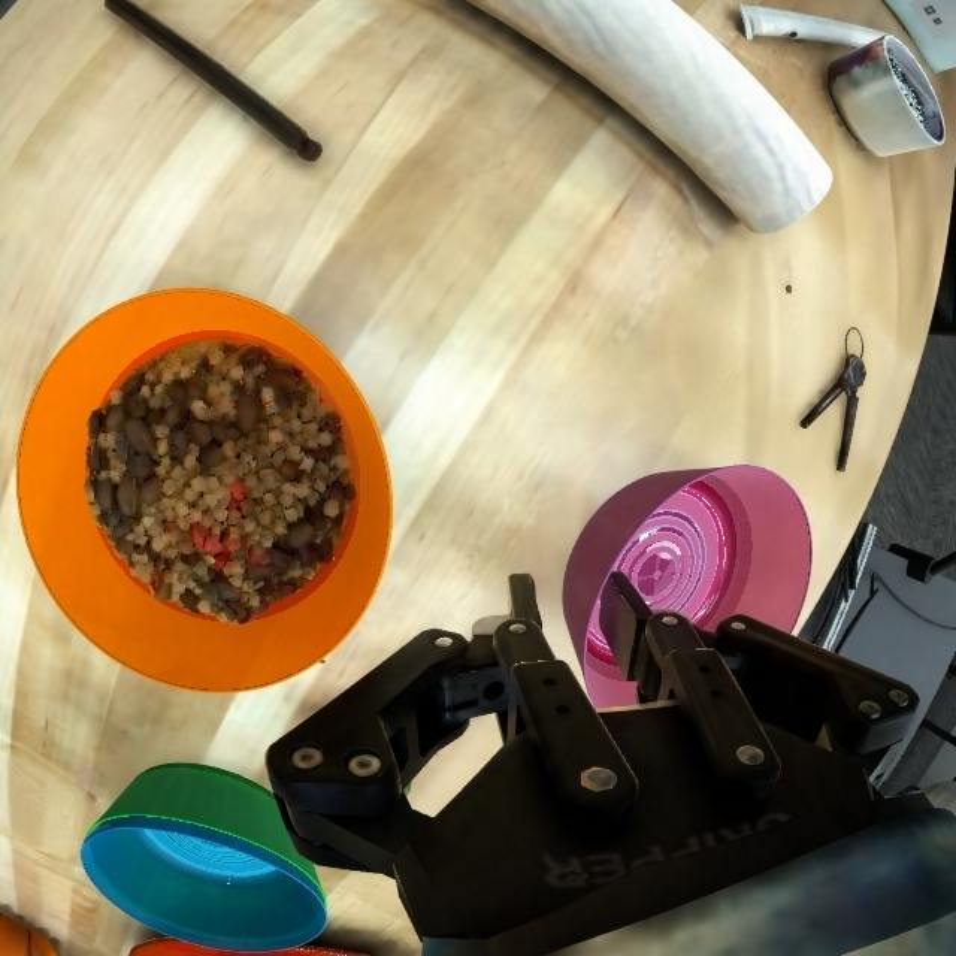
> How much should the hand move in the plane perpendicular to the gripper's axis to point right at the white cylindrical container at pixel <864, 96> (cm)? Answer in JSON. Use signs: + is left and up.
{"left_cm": -20.9, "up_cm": 27.1}
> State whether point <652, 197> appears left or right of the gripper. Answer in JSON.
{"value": "right"}
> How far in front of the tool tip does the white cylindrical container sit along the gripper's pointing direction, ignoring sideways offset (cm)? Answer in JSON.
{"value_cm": 5.5}
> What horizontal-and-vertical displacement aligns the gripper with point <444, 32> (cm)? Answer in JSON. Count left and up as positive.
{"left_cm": 4.3, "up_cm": 22.5}
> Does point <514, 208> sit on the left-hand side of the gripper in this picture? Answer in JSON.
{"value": true}
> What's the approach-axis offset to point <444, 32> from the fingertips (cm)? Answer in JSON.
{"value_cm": 2.3}
